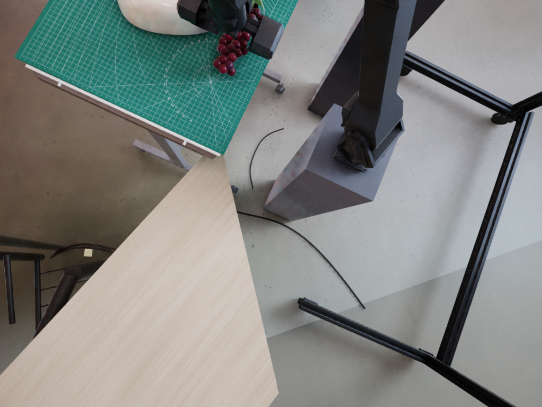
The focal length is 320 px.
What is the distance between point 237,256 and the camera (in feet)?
2.19

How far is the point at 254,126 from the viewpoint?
1.42 meters

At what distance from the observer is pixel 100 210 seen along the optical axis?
130.4cm

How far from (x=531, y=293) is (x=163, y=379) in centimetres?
169.4

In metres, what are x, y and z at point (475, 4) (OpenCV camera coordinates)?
(1.048, -1.021, 1.624)

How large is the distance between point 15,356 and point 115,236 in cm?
57.3

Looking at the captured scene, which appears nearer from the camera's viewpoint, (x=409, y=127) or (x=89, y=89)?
(x=89, y=89)

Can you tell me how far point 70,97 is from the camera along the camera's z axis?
1.33 m

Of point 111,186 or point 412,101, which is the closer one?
point 111,186

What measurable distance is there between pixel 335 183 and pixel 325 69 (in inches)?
43.02

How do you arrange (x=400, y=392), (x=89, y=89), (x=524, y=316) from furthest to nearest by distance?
(x=524, y=316) → (x=400, y=392) → (x=89, y=89)

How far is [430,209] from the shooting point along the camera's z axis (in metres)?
1.48

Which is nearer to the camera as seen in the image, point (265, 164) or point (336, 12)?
point (265, 164)

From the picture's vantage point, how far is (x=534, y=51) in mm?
1639

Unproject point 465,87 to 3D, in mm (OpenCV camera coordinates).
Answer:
(874, -522, 1420)

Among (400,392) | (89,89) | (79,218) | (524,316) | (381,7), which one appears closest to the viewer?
(381,7)

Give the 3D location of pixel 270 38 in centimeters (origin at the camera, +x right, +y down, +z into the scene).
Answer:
(0.0, -29.0, 55.8)

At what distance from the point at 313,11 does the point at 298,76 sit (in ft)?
1.10

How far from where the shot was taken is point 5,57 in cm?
132.1

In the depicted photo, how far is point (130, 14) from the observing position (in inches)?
25.03

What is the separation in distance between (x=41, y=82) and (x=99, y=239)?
2.321 ft

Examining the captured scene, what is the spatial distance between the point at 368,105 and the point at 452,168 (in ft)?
4.35

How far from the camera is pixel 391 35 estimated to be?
0.31m
